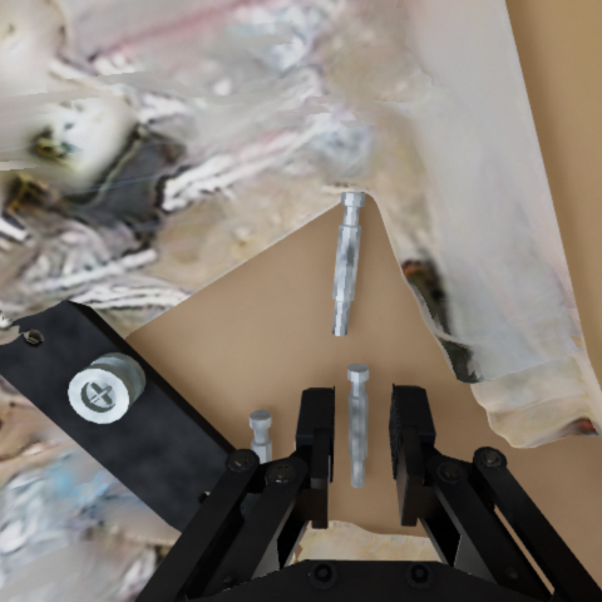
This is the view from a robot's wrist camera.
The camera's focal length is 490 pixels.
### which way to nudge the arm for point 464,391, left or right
right

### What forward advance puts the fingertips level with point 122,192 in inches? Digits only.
0.3

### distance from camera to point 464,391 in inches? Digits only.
5.6

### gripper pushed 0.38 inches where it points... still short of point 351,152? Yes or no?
Yes.

